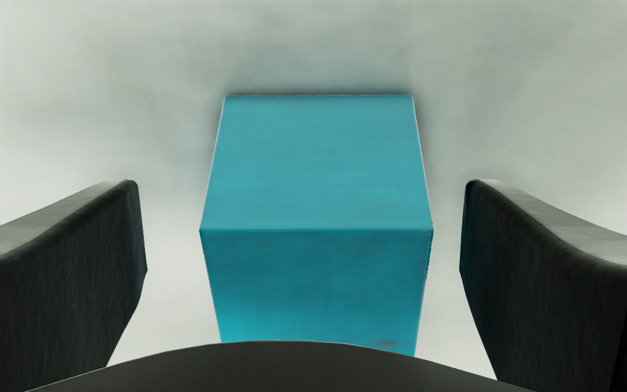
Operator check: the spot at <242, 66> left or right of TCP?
Pretty sure it's left.

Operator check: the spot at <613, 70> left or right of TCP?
Pretty sure it's right.

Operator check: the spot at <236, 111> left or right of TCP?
Pretty sure it's left.

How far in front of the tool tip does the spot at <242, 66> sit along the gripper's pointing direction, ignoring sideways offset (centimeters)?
1.1 centimeters in the pointing direction.

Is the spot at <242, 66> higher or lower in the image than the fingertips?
In the image, the spot at <242, 66> appears higher than the fingertips.

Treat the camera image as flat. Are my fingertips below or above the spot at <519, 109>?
The fingertips appear below the spot at <519, 109> in the camera image.

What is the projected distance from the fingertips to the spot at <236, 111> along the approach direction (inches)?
0.3 inches from the fingertips.

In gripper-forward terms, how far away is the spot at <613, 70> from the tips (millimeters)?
I'd say 11 millimeters.

